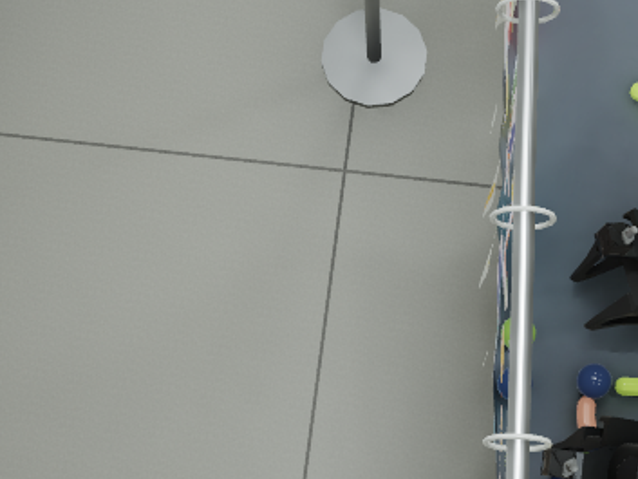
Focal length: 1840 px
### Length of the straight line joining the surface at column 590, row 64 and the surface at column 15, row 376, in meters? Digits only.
1.07

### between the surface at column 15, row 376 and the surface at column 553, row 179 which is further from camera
surface at column 15, row 376

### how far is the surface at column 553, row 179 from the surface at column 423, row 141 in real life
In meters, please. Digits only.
0.82

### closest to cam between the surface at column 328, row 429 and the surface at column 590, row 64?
surface at column 590, row 64

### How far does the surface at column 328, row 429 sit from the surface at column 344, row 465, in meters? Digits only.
0.06

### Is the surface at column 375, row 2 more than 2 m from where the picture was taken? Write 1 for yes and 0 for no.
1

